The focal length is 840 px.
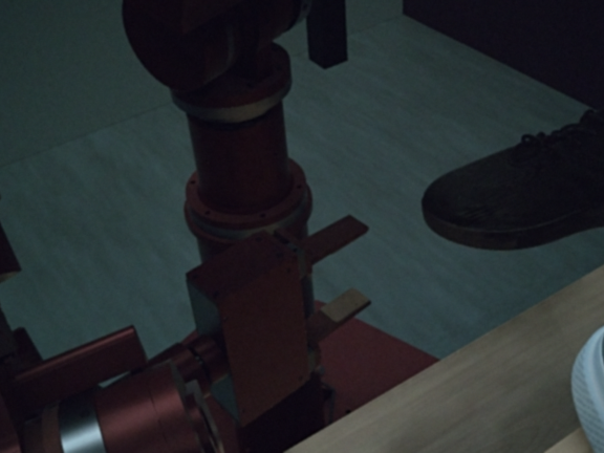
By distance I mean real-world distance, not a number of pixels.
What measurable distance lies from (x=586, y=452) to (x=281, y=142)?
547mm

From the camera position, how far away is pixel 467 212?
73.9 centimetres

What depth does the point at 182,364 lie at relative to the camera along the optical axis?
0.61m

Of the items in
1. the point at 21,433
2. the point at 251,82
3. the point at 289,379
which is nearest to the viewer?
the point at 21,433

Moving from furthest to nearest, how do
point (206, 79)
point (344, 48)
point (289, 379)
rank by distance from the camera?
point (344, 48) → point (206, 79) → point (289, 379)

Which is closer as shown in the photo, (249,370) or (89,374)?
(89,374)

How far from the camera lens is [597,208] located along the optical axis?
2.467ft

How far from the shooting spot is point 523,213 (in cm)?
73.3

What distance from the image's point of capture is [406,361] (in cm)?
135.4

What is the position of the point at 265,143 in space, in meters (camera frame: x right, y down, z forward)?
(-0.037, -0.084, 0.846)

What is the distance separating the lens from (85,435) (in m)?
0.28

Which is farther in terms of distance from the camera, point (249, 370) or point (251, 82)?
point (251, 82)

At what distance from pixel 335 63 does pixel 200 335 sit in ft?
6.76

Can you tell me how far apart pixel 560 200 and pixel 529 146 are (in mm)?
59

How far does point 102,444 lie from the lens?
278 mm

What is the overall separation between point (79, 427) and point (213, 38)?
19.54 inches

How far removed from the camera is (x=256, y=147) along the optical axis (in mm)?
842

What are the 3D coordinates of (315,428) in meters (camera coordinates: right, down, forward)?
(0.018, 0.277, 1.146)

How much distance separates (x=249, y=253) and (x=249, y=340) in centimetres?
6.6

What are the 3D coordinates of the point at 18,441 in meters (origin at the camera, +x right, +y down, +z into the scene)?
(-0.095, 0.072, 0.279)

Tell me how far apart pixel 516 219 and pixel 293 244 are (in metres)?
0.22

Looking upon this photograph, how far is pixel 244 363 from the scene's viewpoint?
25.02 inches

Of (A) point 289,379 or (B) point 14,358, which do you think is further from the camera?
(A) point 289,379
